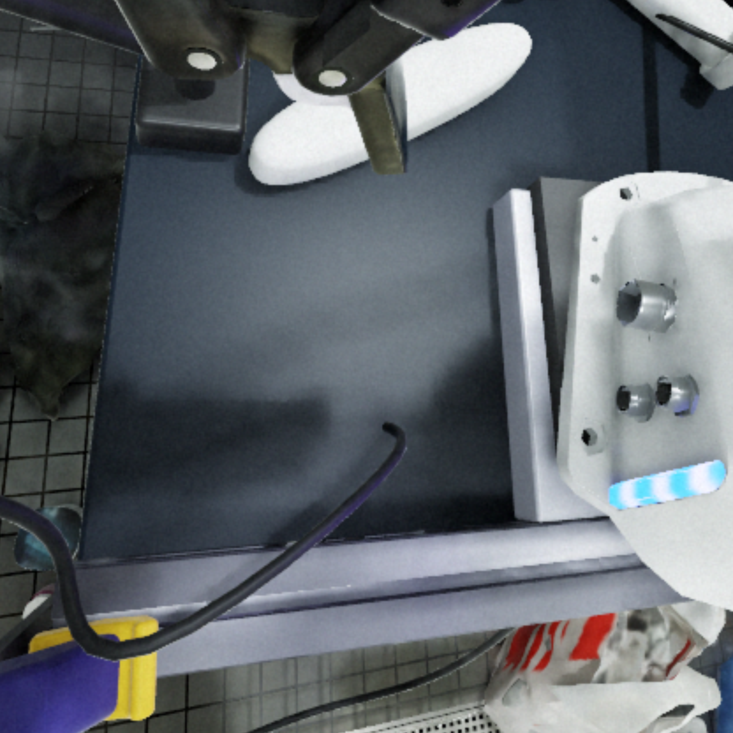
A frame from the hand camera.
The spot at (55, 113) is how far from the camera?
1.23 m
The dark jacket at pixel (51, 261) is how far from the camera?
1.13 m
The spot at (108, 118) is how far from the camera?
1.25 m
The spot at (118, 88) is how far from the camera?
1.25 m
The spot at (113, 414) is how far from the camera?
0.34 m
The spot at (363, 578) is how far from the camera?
0.33 m
